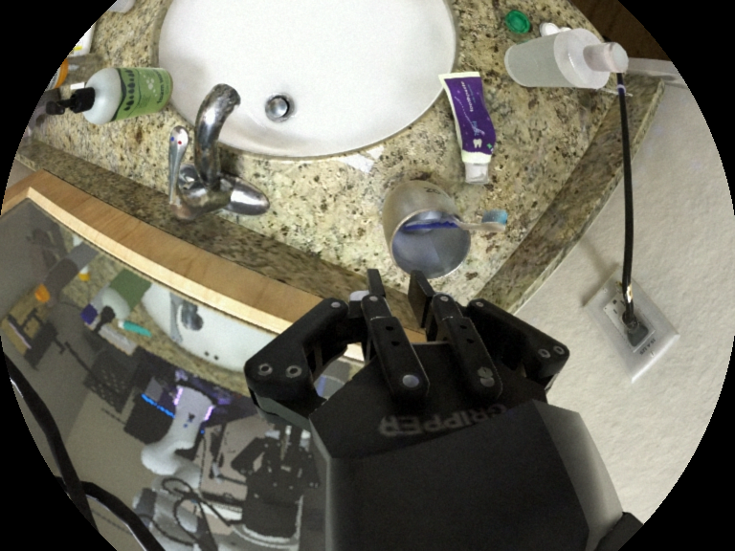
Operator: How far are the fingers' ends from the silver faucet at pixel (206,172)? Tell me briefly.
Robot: About 0.243 m.
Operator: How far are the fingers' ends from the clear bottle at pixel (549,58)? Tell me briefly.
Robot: About 0.249 m.
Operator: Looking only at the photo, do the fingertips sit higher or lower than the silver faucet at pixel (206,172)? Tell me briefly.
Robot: In the photo, the fingertips appear lower than the silver faucet at pixel (206,172).
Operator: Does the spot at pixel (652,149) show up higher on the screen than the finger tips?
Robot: Yes.
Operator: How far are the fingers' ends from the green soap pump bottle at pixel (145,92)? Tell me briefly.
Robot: About 0.352 m.
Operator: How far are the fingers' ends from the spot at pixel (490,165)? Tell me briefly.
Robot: About 0.234 m.
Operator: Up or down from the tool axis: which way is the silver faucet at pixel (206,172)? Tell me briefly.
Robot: You'd move up.
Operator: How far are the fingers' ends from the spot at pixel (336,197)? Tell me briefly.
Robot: About 0.189 m.
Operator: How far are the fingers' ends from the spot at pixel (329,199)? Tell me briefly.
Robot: About 0.192 m.
